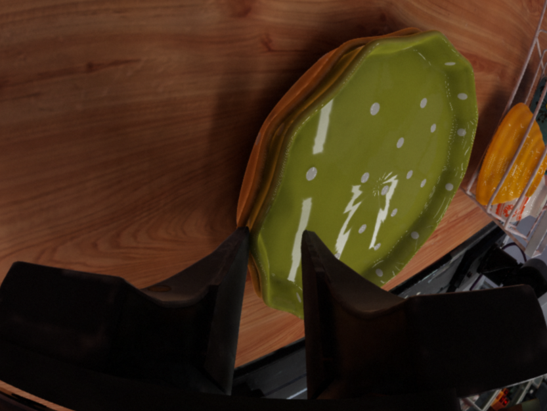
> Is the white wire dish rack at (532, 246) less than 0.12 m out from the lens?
no
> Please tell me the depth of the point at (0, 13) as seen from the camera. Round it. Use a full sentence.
The camera is separated from the point at (0, 13) by 0.07 m.
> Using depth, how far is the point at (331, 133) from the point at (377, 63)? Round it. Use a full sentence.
The straight-line distance between the point at (331, 133) and the point at (377, 63) is 0.04 m.
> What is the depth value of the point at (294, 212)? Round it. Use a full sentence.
The scene depth at the point at (294, 212) is 0.17 m.
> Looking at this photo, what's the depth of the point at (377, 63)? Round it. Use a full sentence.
In this image, the depth of the point at (377, 63) is roughly 0.15 m.
